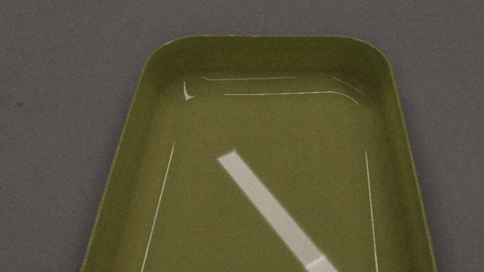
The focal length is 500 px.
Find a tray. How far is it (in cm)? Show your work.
Position in the image: (336, 263)
Opposite edges: (98, 208), (425, 212)
Size in the image = √((425 - 98)² + (212 - 208)²) = 327 px
True size ≈ 8.7 cm
Depth = focal length × true size / size in the image = 500 × 8.7 / 327 = 13.3 cm
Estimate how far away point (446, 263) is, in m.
0.142
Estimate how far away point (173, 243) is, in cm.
14.4
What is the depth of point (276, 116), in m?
0.179
